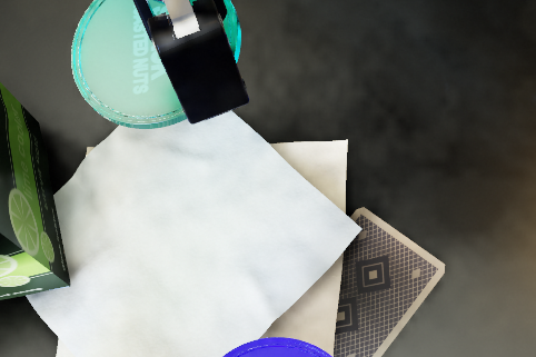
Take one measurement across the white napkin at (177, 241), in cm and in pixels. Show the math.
Actual span ≈ 16.7 cm
Edges: (69, 350), (272, 147)
Span in pixels = √((272 − 69)² + (350 − 147)²) = 287 px
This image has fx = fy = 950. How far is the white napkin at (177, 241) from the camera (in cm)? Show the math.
Distance = focal length × actual span ÷ span in pixels = 950 × 16.7 ÷ 287 = 55.3 cm
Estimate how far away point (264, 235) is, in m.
0.552
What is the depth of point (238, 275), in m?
0.543
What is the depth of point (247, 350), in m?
0.469
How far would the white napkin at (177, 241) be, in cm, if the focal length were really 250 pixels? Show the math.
Distance = focal length × actual span ÷ span in pixels = 250 × 16.7 ÷ 287 = 14.5 cm
